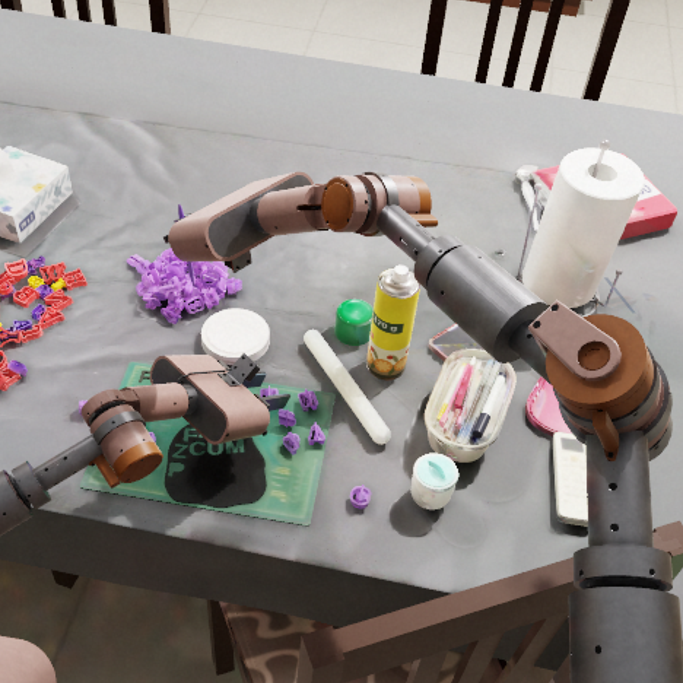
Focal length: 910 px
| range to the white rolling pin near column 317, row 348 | 132 centimeters |
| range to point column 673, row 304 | 147 centimeters |
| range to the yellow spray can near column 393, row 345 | 126 centimeters |
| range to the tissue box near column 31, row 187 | 148 centimeters |
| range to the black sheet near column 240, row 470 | 119 centimeters |
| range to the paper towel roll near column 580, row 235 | 132 centimeters |
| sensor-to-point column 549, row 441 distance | 126 centimeters |
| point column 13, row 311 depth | 136 centimeters |
